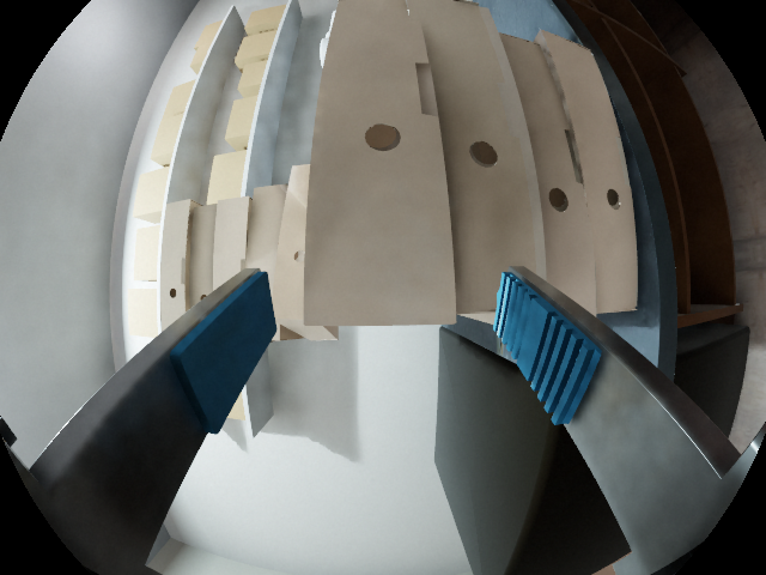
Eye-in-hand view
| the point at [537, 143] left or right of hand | right |
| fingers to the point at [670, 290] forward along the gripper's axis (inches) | 1.7 |
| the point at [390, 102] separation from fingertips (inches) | 4.0 |
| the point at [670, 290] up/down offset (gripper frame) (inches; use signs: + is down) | 0.6 |
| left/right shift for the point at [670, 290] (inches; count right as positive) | 8.7 |
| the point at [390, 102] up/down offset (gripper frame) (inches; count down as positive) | -3.0 |
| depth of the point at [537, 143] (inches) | 5.9 |
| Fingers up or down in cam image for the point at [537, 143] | up |
